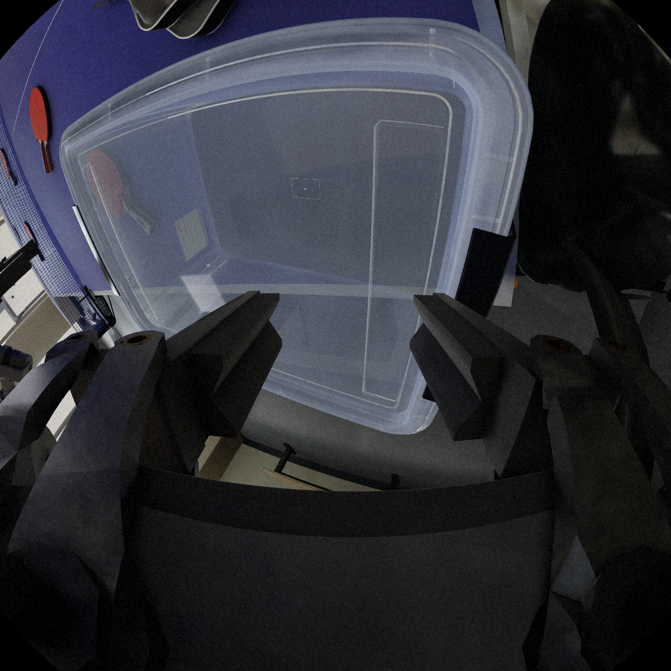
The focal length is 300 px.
Determine, in the wrist camera frame, whether the TCP must shift up or down to point straight at the surface at (567, 260). -> Should be up.
depth of the surface at (656, 229)
In centimetres, please. -> 15.9 cm.
Compute the displacement from the fingertips to the surface at (447, 15) in the end-effector frame. In centimetres, please. -> Should be 8.7 cm right, 24.1 cm up and 11.6 cm forward.
Would the surface at (567, 260) remain out ahead of the end effector after it moves 9.4 cm forward? True or false? -> true
what sideways move puts the gripper in line with the surface at (567, 260) in centimetres? -> Best guess: 23.3 cm right.
Estimate the sideways and vertical offset of the surface at (656, 229) from the gripper's line of sight. In centimetres, please. -> Go 31.3 cm right and 7.7 cm up.
